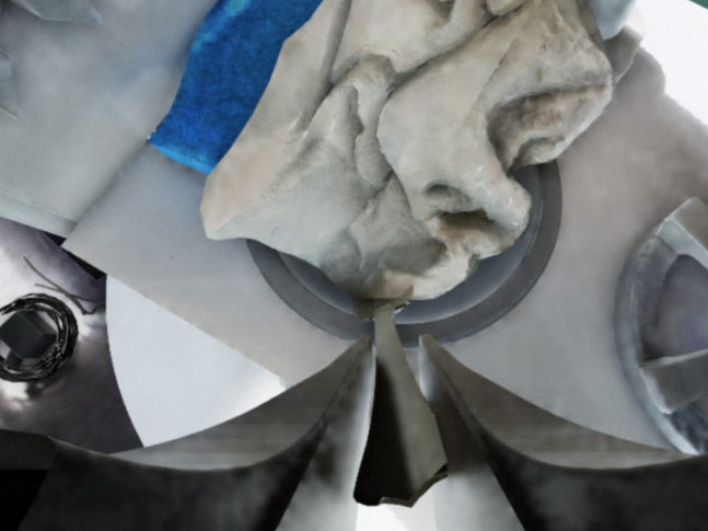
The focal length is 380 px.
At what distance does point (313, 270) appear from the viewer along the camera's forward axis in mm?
217

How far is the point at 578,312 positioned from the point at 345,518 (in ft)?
0.495

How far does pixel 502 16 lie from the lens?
0.495 ft

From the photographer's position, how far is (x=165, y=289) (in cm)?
18.8

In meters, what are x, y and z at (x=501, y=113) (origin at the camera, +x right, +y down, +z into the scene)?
(0.066, -0.068, 0.159)

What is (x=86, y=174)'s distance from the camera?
0.613 feet

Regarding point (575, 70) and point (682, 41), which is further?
point (682, 41)

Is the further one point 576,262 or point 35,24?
point 576,262

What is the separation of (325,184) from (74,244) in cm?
12.4

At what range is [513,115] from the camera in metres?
0.163

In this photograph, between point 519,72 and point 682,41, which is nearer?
point 519,72

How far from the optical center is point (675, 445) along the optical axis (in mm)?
159

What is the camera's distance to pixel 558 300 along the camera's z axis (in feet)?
0.576

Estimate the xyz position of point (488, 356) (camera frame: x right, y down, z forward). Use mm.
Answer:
(64, 42, 173)

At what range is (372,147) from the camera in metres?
0.174

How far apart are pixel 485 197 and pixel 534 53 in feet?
0.198

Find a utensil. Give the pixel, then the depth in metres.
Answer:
(396, 476), 0.072 metres

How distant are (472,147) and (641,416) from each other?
0.145 meters

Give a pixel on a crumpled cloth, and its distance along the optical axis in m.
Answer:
[517,70], 0.145 m
